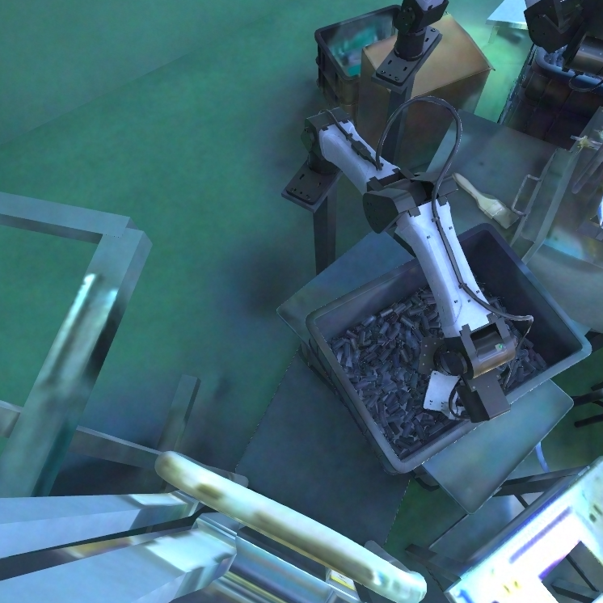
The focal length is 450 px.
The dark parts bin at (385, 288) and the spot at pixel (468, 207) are 36.2 centimetres apart.
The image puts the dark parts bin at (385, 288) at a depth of 83.3 centimetres.
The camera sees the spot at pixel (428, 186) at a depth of 64.6 centimetres.
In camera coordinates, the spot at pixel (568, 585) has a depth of 103.6 centimetres.
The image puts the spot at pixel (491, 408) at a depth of 61.4 centimetres.
